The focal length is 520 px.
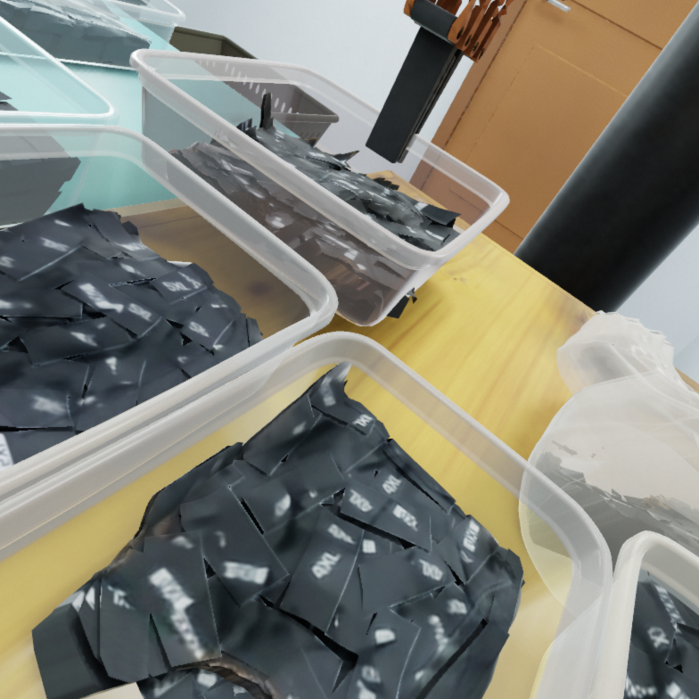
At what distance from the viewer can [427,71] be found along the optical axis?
0.959 ft

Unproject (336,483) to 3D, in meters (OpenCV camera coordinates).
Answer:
(-0.004, 0.041, 0.158)

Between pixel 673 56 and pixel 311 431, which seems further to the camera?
pixel 673 56

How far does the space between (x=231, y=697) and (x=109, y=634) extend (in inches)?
1.20

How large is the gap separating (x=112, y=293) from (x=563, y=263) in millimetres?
604

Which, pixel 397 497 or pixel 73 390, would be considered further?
pixel 397 497

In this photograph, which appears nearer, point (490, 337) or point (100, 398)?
point (100, 398)

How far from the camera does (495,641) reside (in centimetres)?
14.2

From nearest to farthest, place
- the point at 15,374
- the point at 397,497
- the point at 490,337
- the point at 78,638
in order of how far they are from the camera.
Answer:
the point at 78,638 < the point at 15,374 < the point at 397,497 < the point at 490,337

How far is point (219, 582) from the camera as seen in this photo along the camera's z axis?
0.127 m

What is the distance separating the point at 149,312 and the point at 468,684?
0.143m

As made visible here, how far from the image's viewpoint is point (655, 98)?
1.882ft

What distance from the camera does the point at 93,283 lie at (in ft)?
0.555

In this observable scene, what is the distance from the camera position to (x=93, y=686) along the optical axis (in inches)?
3.97

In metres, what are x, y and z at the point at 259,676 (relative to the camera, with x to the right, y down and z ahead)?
(-0.020, 0.075, 0.116)

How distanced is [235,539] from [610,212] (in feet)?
2.029

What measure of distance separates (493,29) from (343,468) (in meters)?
0.277

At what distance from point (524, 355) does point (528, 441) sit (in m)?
0.079

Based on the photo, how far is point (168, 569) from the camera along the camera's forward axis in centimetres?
12.5

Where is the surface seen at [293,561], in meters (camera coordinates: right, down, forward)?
(-0.015, 0.056, 0.137)

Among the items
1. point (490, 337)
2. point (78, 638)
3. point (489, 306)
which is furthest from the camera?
point (489, 306)

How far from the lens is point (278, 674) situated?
117 mm

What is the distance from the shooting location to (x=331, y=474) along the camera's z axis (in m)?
0.160
